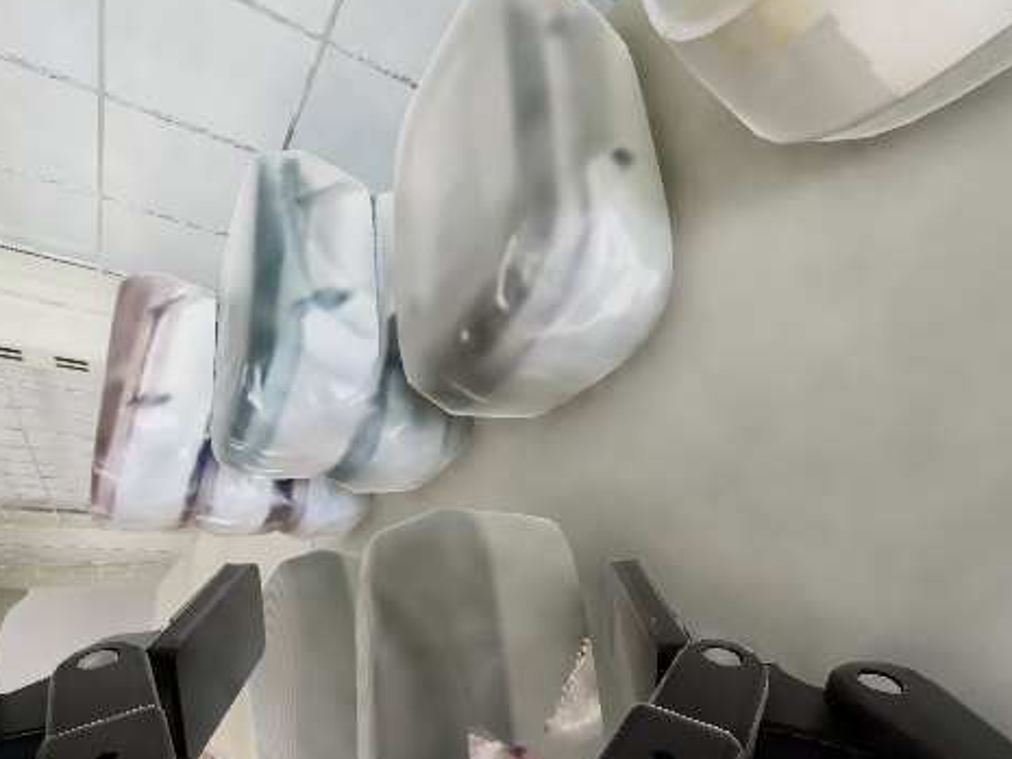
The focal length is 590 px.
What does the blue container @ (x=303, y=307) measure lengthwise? Probably 5.0 inches.
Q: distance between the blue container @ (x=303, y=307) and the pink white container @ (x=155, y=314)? Straight line: 4.9 inches.
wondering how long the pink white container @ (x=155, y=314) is It measures roughly 5.1 inches.
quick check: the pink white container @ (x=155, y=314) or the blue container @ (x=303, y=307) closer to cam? Pretty sure it's the blue container.
